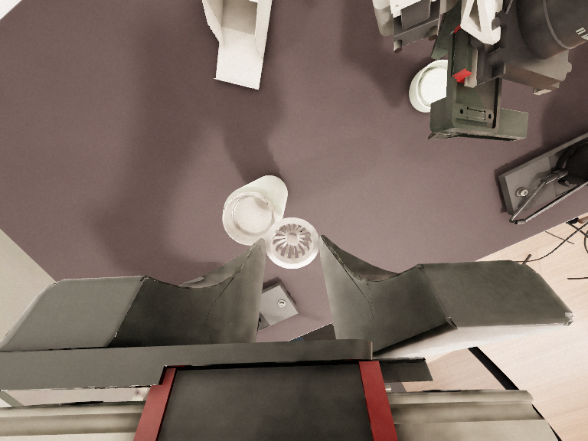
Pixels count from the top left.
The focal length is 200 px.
the white open cardboard box near [243, 24] distance from viewpoint (mm): 274
the surface at [566, 107] distance from viewpoint (mm): 302
the surface at [243, 182] distance from viewpoint (mm): 339
